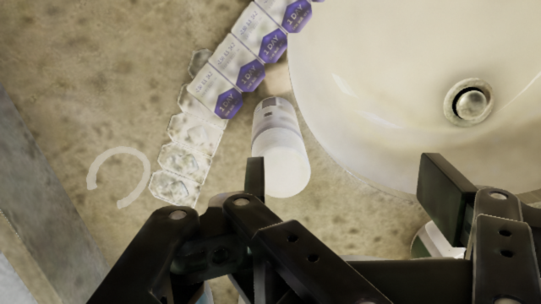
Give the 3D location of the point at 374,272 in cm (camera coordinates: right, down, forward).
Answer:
(2.4, 2.8, 9.2)

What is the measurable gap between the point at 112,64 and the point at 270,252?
28.6 centimetres

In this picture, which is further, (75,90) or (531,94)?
(531,94)

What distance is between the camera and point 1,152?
1.006ft

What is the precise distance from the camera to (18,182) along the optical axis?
314 mm

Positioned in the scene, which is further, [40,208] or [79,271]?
[79,271]

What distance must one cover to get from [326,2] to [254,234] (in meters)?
0.363

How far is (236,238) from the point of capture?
0.117 metres

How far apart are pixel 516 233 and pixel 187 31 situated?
28.2 centimetres

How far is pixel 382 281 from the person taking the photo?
89 millimetres

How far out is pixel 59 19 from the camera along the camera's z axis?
315 mm

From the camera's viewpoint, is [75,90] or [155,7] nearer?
[155,7]

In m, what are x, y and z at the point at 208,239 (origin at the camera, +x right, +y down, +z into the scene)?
(-0.018, 0.025, 0.114)

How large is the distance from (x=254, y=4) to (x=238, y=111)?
8.8cm

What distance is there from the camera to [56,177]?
361 millimetres

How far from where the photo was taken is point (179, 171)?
362mm

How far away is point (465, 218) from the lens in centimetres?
13.0
